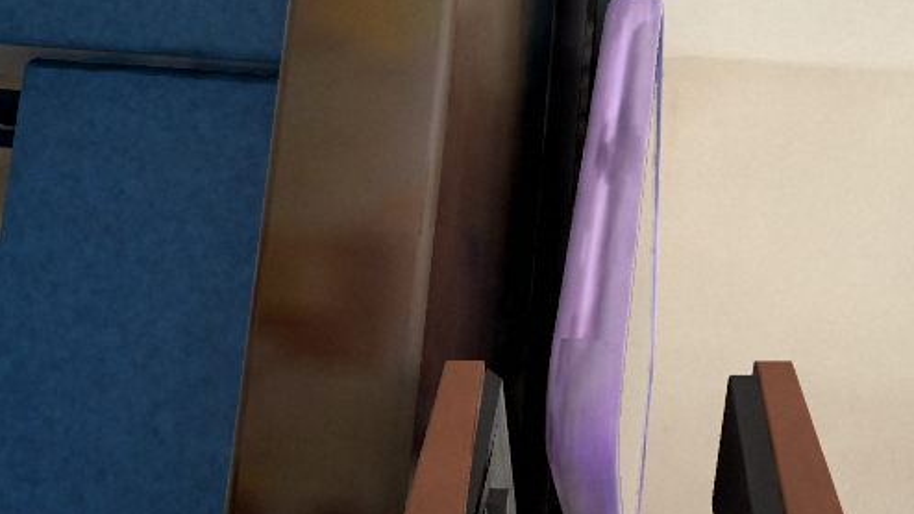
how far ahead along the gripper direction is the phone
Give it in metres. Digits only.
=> 0.031
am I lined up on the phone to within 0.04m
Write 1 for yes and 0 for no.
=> 1
